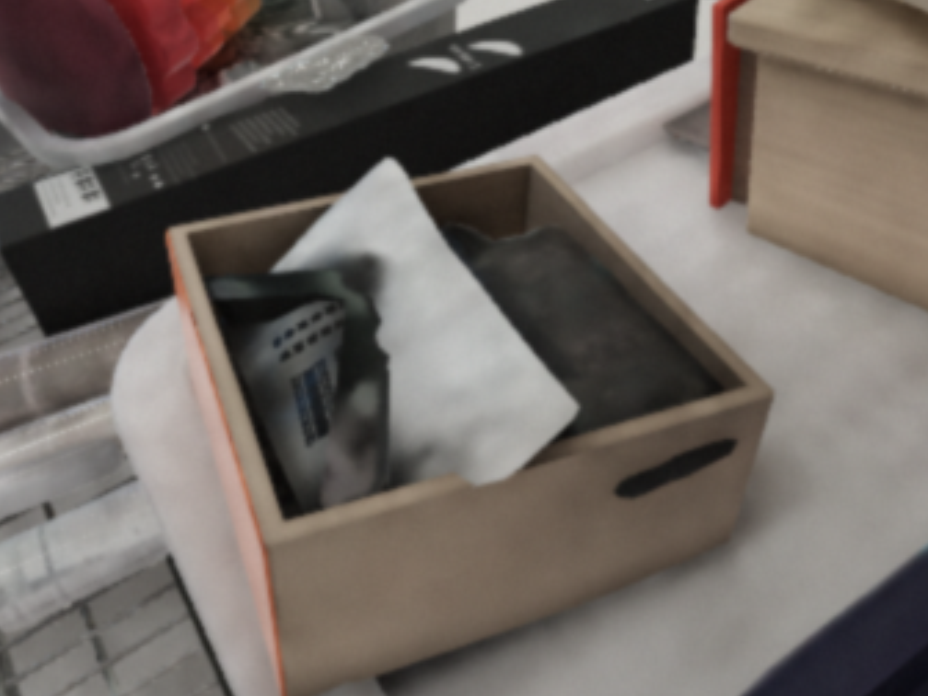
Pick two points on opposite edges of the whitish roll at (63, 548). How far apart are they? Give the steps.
Physical size ~ 4.0 cm
Edges: (50, 519), (86, 596)
Size in the image = sqrt((86 - 50)**2 + (596 - 519)**2) = 85 px
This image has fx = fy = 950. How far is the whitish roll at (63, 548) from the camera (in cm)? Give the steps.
Distance = focal length * physical size / size in the image = 950 * 4.0 / 85 = 44.7 cm
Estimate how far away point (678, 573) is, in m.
0.264
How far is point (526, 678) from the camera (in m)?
0.247
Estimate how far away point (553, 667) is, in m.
0.248
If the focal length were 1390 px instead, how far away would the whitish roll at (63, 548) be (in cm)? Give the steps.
Distance = focal length * physical size / size in the image = 1390 * 4.0 / 85 = 65.4 cm
